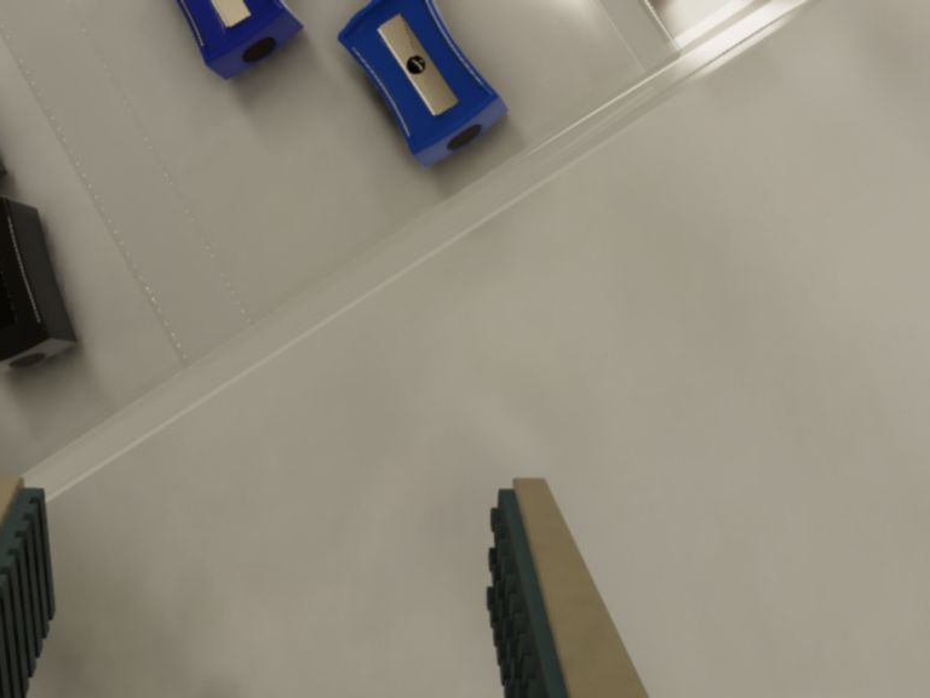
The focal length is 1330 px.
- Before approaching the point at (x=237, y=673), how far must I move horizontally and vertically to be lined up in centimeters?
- Left 1.1 cm, down 7.4 cm.
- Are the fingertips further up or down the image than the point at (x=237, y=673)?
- Up.
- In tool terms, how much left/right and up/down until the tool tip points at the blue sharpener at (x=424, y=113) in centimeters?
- Right 2.6 cm, up 3.6 cm.
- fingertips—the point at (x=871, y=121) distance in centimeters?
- 14.4 cm.
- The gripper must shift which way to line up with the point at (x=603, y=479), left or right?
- Right.
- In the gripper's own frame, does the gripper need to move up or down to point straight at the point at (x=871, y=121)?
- Up.
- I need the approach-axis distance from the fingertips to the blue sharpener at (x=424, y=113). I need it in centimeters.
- 9.6 cm.
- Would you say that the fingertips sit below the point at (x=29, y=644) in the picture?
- No.
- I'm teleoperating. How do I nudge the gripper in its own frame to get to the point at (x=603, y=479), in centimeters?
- Right 6.1 cm, down 2.9 cm, forward 6.9 cm.
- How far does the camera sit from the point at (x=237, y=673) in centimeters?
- 27.4 cm.
